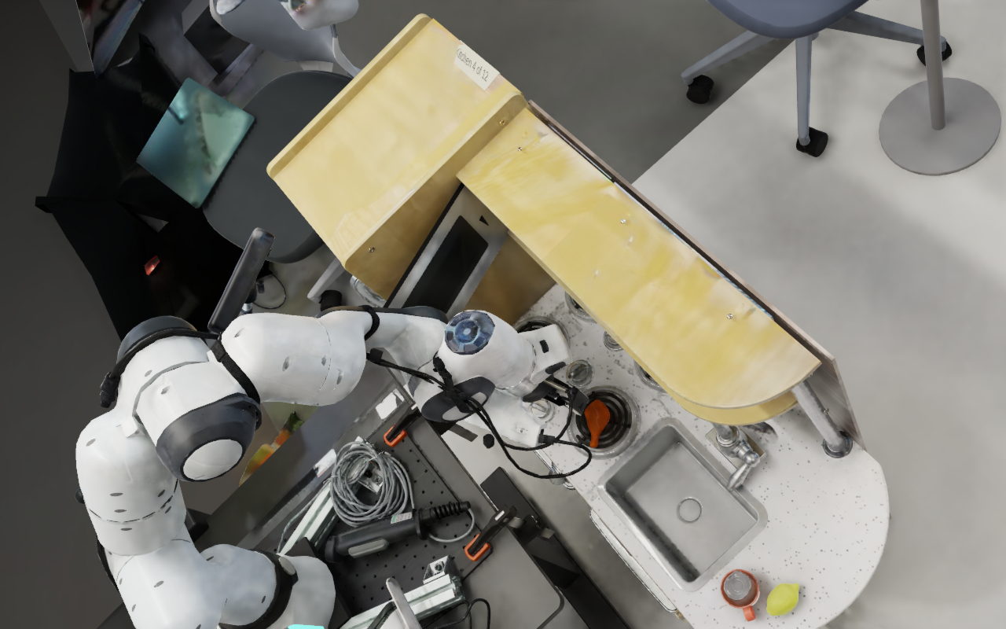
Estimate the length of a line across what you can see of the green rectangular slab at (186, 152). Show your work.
Physical size ≈ 27.1 cm
Edge pixels: (166, 185), (221, 97)
Apparent size = sqrt((221 - 166)^2 + (185 - 97)^2) = 104 px
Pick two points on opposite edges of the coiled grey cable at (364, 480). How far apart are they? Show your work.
Physical size ≈ 12.5 cm
Edge pixels: (330, 491), (400, 470)
Apparent size = sqrt((400 - 330)^2 + (491 - 470)^2) = 73 px
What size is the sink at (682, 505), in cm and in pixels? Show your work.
Physical size ≈ 25.1 cm
Edge pixels: (629, 449), (732, 558)
Apparent size = sqrt((732 - 629)^2 + (558 - 449)^2) = 150 px
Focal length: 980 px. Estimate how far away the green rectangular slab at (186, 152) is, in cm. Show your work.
Depth = focal length * physical size / apparent size = 980 * 27.1 / 104 = 255.4 cm
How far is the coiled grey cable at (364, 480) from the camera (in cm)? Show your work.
Depth = focal length * physical size / apparent size = 980 * 12.5 / 73 = 167.8 cm
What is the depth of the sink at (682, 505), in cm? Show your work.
Depth = focal length * physical size / apparent size = 980 * 25.1 / 150 = 164.0 cm
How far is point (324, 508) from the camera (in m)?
1.67
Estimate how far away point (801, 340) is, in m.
1.23
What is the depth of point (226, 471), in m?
1.12
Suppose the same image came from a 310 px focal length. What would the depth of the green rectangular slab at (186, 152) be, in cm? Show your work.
Depth = focal length * physical size / apparent size = 310 * 27.1 / 104 = 80.8 cm
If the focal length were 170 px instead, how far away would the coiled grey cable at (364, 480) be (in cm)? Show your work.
Depth = focal length * physical size / apparent size = 170 * 12.5 / 73 = 29.1 cm
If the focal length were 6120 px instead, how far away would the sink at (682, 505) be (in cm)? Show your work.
Depth = focal length * physical size / apparent size = 6120 * 25.1 / 150 = 1024.1 cm
